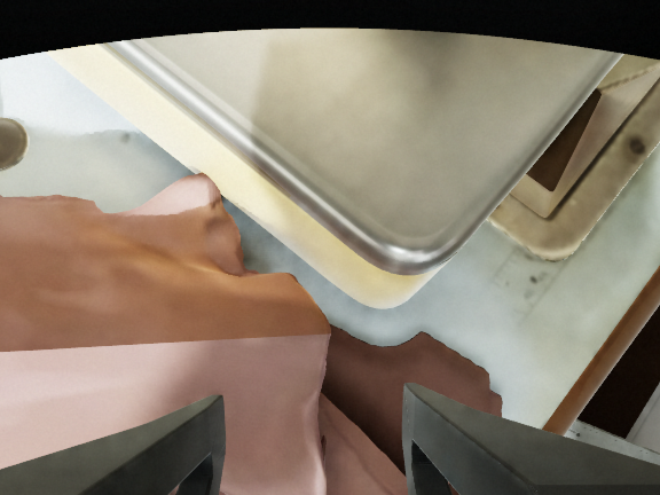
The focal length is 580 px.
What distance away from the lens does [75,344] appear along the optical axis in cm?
15.4

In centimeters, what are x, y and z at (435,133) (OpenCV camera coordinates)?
(2.7, -2.9, 14.8)

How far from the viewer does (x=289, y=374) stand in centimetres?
17.0

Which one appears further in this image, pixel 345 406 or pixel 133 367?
pixel 345 406

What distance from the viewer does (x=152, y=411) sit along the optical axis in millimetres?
167

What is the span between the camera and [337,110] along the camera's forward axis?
0.491 ft

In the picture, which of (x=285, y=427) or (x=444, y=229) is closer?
(x=444, y=229)

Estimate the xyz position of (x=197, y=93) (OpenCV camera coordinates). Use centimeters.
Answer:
(-3.4, -4.0, 15.2)

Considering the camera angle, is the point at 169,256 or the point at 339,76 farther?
the point at 169,256

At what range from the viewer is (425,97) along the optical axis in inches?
5.93

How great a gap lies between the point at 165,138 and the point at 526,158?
4.95 inches

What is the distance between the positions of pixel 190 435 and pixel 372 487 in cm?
11.0

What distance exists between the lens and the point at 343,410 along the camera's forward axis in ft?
0.698

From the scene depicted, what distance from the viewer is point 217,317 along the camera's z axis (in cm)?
16.6

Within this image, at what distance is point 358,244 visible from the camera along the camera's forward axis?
0.144 metres

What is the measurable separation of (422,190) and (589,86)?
0.181 ft
